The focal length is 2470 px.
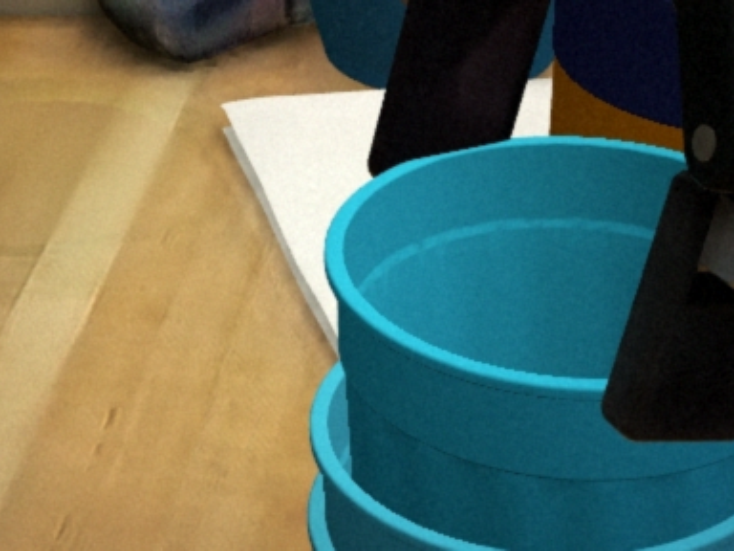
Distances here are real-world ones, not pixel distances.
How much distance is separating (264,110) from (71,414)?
0.195 m

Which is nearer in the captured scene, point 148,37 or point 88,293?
point 88,293

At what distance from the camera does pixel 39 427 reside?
0.778 metres

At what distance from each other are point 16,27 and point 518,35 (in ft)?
2.234

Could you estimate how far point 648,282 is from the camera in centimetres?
32.5

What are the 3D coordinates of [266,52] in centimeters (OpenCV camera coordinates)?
(-4.2, -9.2, 102.4)

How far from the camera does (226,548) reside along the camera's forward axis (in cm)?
72.3

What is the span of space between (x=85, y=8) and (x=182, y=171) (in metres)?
0.152

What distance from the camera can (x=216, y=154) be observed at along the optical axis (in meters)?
0.943

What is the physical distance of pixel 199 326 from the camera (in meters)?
0.832

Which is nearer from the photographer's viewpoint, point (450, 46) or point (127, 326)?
point (450, 46)

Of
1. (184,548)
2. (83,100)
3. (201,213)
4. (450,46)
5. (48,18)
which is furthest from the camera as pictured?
(48,18)

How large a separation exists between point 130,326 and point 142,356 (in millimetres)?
20

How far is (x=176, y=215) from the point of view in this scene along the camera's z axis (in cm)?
90.1

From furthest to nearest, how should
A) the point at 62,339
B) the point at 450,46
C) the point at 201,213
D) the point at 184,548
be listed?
1. the point at 201,213
2. the point at 62,339
3. the point at 184,548
4. the point at 450,46

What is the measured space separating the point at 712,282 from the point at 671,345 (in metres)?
0.012

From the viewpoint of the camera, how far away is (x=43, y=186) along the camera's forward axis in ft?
3.018

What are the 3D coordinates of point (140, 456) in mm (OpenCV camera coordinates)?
(-70, 56, 764)

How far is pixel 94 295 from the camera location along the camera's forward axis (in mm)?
850

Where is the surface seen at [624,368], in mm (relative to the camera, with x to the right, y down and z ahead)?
(34, 12, 330)

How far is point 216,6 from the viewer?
1005mm

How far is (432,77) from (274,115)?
0.550m

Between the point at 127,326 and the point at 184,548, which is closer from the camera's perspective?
the point at 184,548
